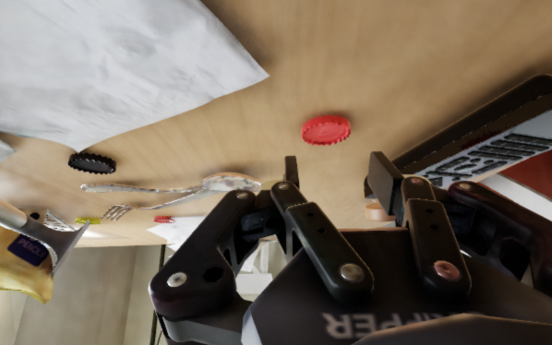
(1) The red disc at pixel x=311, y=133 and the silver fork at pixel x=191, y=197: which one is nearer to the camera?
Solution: The red disc.
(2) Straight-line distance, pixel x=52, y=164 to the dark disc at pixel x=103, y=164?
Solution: ~4.9cm.
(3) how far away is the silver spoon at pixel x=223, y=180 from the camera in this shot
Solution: ~27.2cm.
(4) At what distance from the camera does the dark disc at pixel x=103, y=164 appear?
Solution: ~22.3cm.
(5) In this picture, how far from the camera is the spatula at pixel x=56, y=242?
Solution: ~33.8cm.
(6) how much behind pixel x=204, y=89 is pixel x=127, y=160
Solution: ~9.2cm.
